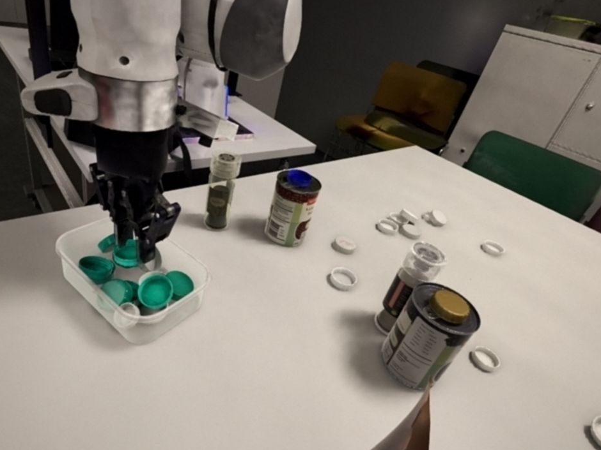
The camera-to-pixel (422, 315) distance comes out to 40 cm.
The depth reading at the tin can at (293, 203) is 57 cm.
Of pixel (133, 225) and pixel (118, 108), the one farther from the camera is pixel (133, 225).
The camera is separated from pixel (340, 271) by 59 cm.
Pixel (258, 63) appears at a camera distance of 34 cm.
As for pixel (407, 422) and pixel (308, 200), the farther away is pixel (308, 200).
